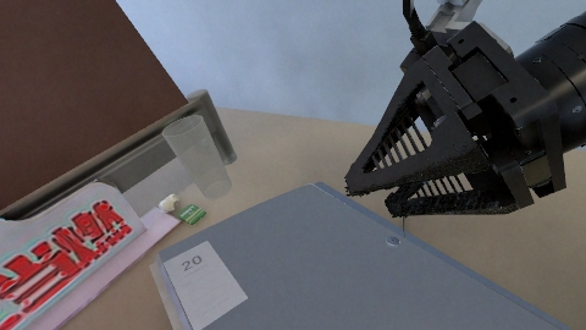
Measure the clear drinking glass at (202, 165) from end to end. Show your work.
Physical size: about 13.6 cm
Edge pixels: (179, 119), (218, 197)
Size in the image = sqrt((218 - 179)^2 + (197 - 119)^2) = 87 px
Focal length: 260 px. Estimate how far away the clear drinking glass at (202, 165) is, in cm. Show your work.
Distance from the camera = focal length * physical size / size in the image = 260 * 13.6 / 87 = 40.6 cm
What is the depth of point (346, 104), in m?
1.779
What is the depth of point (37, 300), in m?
0.334
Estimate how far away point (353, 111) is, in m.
1.783
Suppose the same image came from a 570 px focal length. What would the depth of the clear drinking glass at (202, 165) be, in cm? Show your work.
Distance from the camera = focal length * physical size / size in the image = 570 * 13.6 / 87 = 89.1 cm
